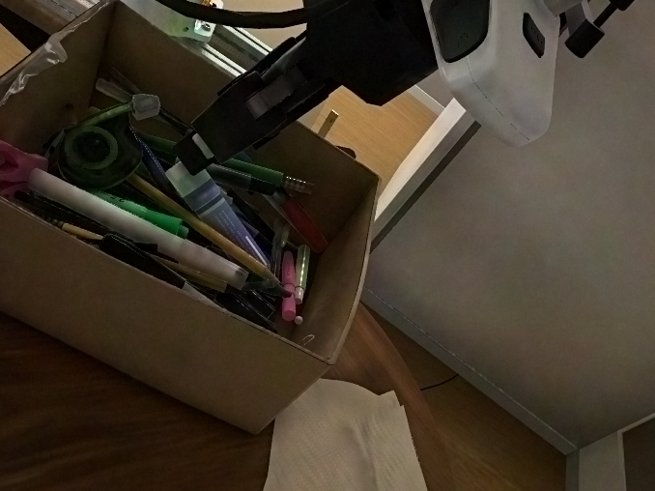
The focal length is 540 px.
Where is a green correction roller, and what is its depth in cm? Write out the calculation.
Location: (93, 153)
Edge pixels: (58, 164), (138, 138)
Size in pixels = √((138 - 58)² + (164 - 138)²) = 84 px
Actual size ≈ 5.5 cm
Depth = focal length × actual size / size in pixels = 540 × 5.5 / 84 = 35.4 cm
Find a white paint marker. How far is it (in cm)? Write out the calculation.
Location: (120, 220)
Edge pixels: (30, 174), (178, 249)
Size in pixels = √((178 - 30)² + (249 - 174)²) = 166 px
Actual size ≈ 9.9 cm
Depth = focal length × actual size / size in pixels = 540 × 9.9 / 166 = 32.2 cm
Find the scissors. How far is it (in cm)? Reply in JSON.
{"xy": [17, 167], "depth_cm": 32.0}
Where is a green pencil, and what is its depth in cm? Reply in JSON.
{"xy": [236, 165], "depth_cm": 40.2}
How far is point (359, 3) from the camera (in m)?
0.24
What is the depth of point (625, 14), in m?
1.26
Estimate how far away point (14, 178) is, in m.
0.32
